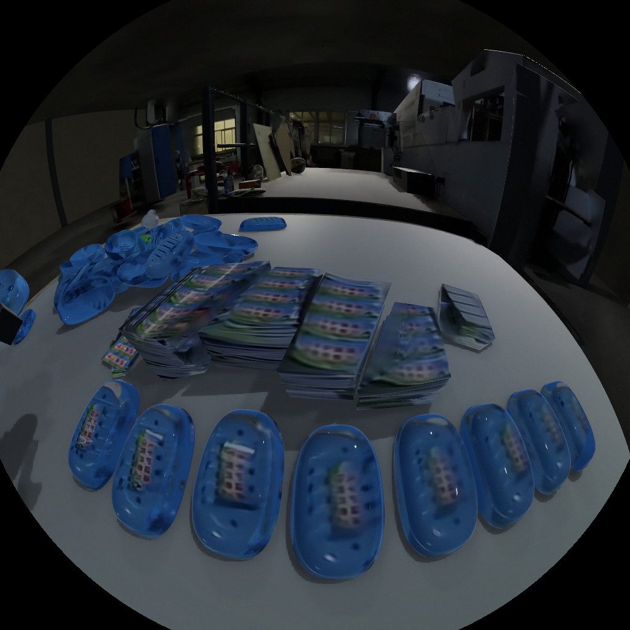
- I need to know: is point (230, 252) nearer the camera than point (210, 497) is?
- no
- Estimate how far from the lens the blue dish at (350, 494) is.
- 109 mm
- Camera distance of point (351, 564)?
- 75 mm
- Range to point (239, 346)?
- 185 mm
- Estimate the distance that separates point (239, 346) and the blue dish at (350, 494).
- 136 mm
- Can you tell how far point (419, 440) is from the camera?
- 135 mm
